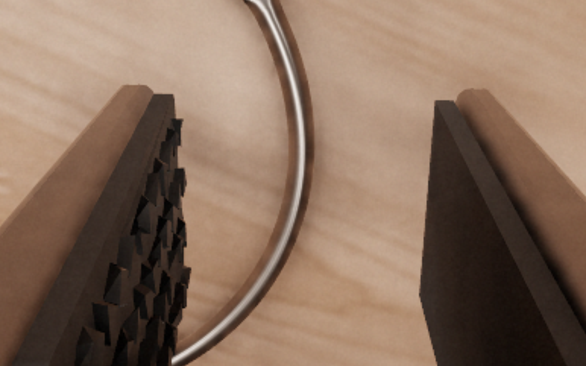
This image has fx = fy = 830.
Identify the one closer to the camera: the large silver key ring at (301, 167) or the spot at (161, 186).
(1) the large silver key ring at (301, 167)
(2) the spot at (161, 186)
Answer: (2) the spot at (161, 186)
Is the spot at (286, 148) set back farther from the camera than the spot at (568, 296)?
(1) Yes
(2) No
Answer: (1) Yes
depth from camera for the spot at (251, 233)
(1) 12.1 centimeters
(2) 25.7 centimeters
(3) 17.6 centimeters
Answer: (1) 12.1 centimeters
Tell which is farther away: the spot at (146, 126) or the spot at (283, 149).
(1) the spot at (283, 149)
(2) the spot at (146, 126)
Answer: (1) the spot at (283, 149)
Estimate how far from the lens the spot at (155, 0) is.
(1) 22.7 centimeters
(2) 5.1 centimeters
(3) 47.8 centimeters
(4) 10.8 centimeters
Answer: (4) 10.8 centimeters
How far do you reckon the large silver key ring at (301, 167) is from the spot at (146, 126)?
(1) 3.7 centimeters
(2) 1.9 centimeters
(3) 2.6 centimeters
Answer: (1) 3.7 centimeters
